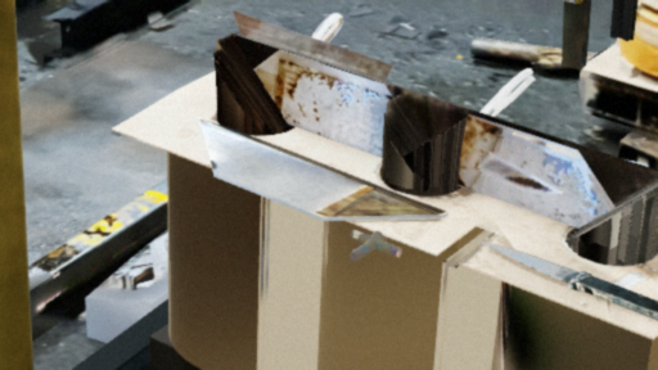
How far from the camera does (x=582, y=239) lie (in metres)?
1.533

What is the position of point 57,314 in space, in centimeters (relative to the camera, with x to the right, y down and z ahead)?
(-35.0, 16.6, 209.6)

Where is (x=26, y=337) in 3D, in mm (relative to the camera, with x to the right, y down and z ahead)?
(-249, 125, 1340)

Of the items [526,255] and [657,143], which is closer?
[526,255]

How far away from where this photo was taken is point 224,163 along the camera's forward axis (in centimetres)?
166.8

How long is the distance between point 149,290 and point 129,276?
0.059 meters

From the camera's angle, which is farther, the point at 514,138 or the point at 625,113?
the point at 625,113

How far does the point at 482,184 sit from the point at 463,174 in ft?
0.077

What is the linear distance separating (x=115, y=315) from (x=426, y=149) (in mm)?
579

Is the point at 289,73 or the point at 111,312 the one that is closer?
the point at 289,73

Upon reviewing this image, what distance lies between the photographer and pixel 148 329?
1.934 m

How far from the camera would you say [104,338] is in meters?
2.044

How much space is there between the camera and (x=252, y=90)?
174.5 centimetres

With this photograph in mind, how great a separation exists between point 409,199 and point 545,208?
13.4 centimetres

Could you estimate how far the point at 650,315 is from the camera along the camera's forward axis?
1.448m

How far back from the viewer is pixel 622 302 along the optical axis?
4.796 feet

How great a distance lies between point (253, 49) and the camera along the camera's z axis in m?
1.753
